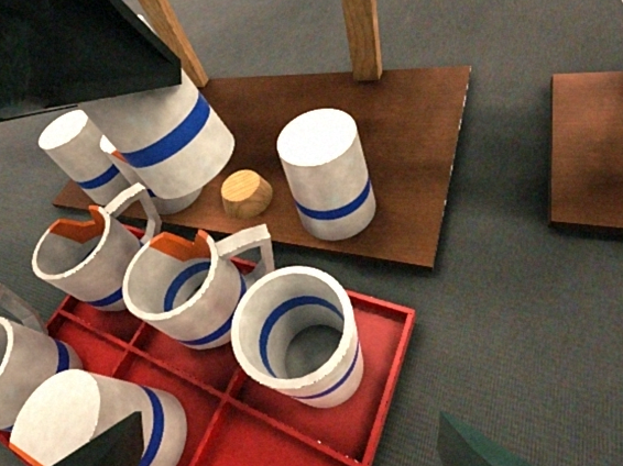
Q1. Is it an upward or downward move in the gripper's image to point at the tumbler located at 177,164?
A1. Up.

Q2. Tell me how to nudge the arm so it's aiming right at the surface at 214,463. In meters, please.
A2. Left: 0.039 m / down: 0.090 m.

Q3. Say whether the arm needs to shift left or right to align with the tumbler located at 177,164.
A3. Left.

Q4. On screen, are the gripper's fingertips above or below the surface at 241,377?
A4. Below.

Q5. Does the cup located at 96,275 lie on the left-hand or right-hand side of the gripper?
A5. Left.

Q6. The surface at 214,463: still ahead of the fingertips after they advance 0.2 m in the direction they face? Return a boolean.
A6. False

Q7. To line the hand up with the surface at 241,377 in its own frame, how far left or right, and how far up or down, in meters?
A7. Left: 0.026 m / down: 0.055 m.

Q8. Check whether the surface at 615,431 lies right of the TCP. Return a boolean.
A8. True

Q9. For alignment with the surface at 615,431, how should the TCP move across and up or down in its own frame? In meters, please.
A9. Right: 0.139 m / down: 0.048 m.

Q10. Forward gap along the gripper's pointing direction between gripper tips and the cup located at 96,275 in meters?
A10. 0.141 m.

